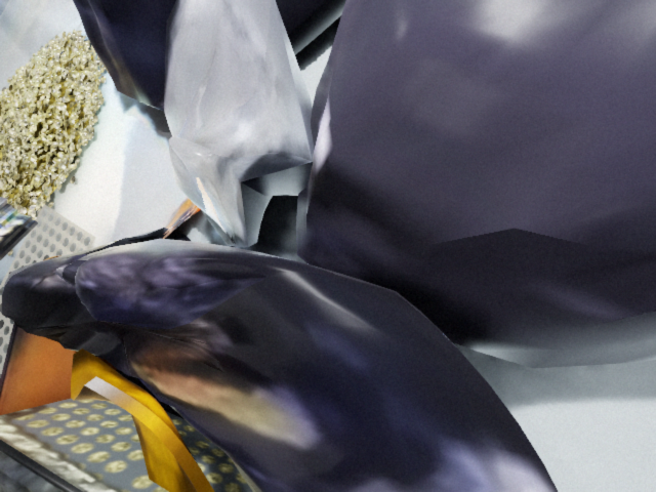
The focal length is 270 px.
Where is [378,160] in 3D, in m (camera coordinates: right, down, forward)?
(0.023, -0.039, 0.122)

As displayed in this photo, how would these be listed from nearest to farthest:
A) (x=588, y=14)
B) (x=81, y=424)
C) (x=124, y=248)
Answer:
1. (x=588, y=14)
2. (x=124, y=248)
3. (x=81, y=424)

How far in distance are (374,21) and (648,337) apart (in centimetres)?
19.1

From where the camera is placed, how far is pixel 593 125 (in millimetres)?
82

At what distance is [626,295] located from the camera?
9.8 cm

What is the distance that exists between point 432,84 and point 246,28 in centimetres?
16.1

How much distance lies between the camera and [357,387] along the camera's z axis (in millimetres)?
103

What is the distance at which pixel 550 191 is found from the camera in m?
0.091

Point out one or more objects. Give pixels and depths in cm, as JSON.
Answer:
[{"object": "white plastic bag", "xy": [230, 136], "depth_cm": 23.9}]

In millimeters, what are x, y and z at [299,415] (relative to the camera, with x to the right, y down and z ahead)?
(-11, 68, 108)

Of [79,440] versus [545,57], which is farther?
[79,440]

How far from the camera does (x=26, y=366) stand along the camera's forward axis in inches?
10.21

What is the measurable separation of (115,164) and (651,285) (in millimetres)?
550

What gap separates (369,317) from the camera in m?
0.112

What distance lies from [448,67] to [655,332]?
5.80 inches

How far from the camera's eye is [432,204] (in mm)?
117

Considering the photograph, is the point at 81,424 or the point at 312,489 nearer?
the point at 312,489

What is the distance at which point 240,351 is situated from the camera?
11.6cm
